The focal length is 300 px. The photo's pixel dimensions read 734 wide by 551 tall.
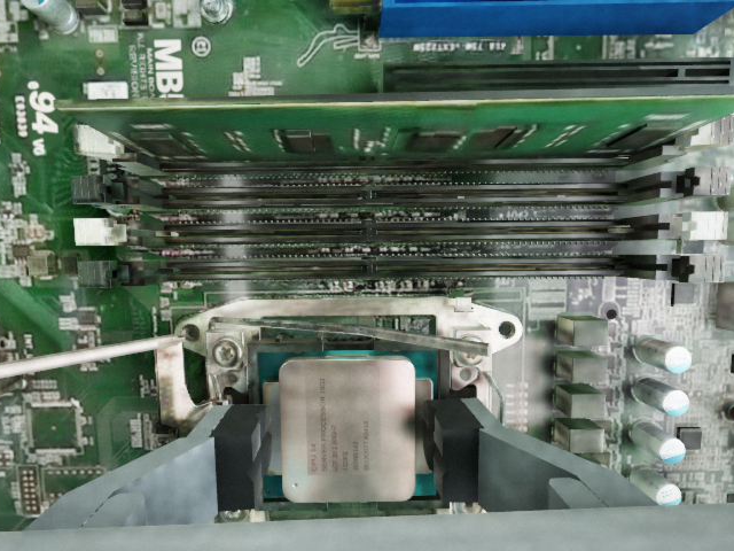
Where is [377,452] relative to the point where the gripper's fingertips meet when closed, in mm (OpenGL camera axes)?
(9, -8, 0)

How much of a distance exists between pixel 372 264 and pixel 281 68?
0.062 m

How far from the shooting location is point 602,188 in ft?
0.291

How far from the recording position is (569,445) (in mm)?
92

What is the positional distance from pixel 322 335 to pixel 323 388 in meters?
0.015

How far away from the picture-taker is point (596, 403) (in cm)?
9.2

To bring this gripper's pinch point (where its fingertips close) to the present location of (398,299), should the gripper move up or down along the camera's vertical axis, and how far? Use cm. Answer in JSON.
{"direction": "up", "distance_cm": 3.6}

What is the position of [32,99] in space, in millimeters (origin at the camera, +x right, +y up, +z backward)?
(-98, 51, -83)

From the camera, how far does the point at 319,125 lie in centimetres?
6.5

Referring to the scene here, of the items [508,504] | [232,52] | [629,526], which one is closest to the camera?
[629,526]

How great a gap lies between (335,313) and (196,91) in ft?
0.250

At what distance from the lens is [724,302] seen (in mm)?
97

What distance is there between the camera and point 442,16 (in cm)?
8.0

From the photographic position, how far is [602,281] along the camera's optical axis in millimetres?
96

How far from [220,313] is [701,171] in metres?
0.128

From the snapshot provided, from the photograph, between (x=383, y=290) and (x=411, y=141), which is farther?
(x=383, y=290)

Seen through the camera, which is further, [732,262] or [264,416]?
[732,262]

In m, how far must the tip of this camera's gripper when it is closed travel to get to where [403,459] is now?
0.019

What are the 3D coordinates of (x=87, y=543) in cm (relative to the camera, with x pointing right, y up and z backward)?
(-3.1, -3.0, -3.2)

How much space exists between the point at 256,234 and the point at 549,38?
101 mm

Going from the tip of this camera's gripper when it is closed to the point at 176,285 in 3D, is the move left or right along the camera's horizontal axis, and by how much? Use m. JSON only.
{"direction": "left", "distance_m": 0.052}

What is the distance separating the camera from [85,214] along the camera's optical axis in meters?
0.086

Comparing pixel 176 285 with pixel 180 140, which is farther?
pixel 176 285

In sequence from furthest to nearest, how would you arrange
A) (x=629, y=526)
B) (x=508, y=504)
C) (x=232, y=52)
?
(x=232, y=52)
(x=508, y=504)
(x=629, y=526)

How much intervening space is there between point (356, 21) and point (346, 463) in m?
0.126

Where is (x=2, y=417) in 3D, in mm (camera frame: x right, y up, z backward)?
(-115, -45, -89)

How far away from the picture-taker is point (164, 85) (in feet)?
0.279
